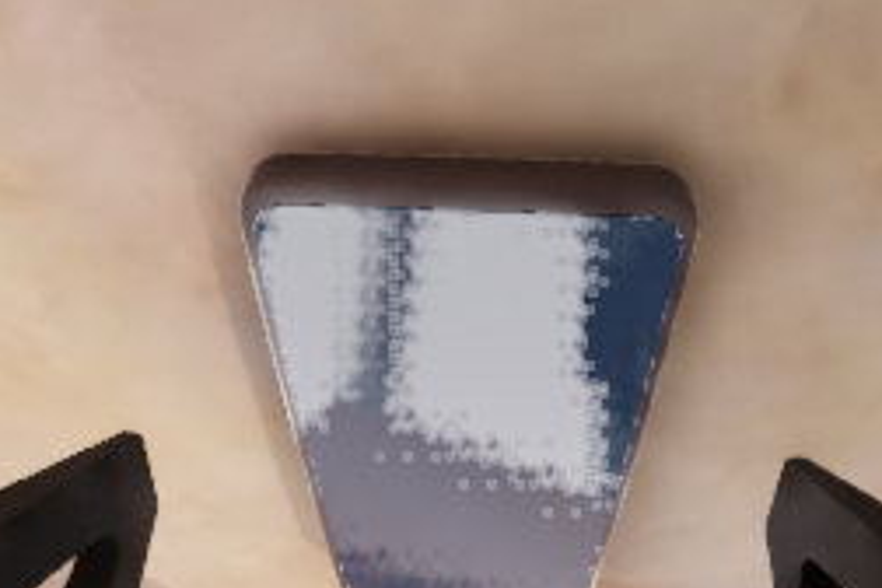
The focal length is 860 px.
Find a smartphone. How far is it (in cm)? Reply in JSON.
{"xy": [502, 323], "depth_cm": 15.4}
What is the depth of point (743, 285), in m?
0.162
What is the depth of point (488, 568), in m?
0.226
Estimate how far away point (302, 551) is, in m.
0.249
